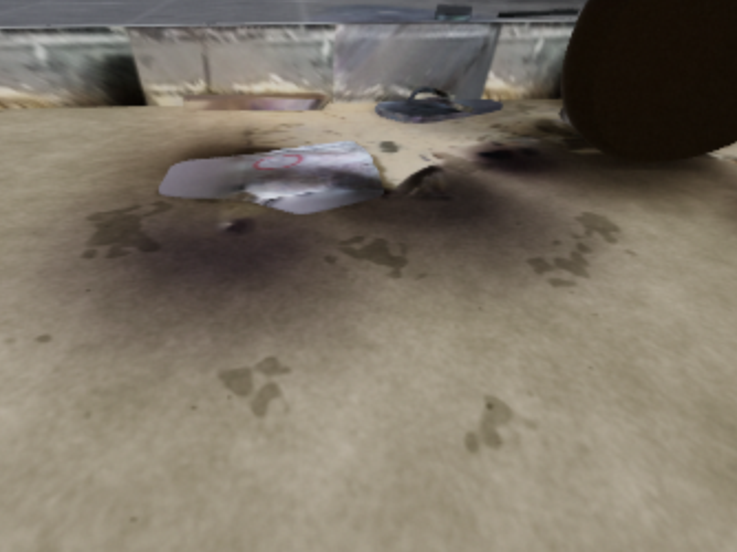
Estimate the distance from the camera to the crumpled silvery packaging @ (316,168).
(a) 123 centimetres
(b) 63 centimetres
(b) 63 centimetres
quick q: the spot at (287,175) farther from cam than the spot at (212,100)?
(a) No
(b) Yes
(a) No
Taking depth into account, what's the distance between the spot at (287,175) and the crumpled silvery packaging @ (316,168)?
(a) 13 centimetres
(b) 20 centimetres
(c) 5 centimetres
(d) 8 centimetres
(c) 5 centimetres
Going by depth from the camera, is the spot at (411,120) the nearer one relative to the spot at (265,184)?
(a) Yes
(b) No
(b) No
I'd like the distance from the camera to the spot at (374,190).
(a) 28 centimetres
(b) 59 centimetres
(b) 59 centimetres
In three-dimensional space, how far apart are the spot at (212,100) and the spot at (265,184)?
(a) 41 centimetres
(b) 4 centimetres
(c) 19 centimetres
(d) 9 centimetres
(a) 41 centimetres
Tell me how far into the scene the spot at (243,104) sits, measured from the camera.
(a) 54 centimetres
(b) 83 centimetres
(b) 83 centimetres
